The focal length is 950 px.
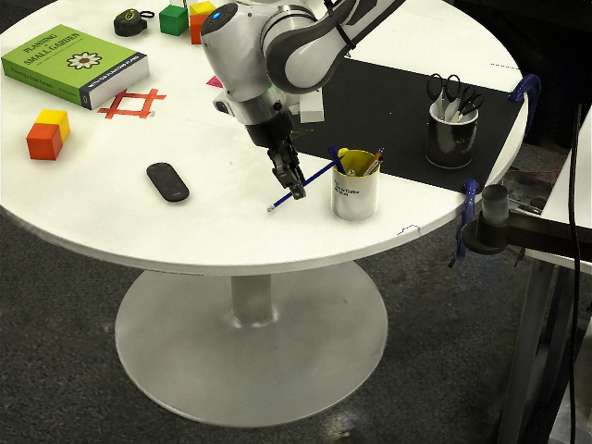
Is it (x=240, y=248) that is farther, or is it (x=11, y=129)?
(x=11, y=129)

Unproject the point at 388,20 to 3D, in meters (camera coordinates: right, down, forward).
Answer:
(0.218, -0.472, 2.229)

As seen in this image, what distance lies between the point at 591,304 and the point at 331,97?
917 mm

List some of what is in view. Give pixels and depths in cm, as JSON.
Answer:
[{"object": "black rounded slab", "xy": [174, 183], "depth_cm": 171.8}, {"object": "scissors", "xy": [473, 96], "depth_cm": 173.2}, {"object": "green book", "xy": [89, 84], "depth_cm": 191.9}]

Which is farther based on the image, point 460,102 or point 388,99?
point 388,99

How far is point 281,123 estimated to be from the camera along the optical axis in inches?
60.01

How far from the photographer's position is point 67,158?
179.5cm

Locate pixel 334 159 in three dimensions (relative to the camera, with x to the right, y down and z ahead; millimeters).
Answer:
(65, -106, 1606)

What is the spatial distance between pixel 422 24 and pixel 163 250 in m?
0.957

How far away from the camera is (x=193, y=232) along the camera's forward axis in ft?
5.327

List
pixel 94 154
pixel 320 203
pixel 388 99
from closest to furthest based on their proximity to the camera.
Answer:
pixel 320 203 → pixel 94 154 → pixel 388 99

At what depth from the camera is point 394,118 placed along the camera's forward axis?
1.896 metres

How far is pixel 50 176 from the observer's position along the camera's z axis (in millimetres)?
1751

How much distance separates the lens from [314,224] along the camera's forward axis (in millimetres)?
1641

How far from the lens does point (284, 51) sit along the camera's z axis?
1356mm

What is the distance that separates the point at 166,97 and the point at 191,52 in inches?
7.65

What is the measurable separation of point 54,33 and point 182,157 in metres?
0.516

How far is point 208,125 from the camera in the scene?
74.13 inches
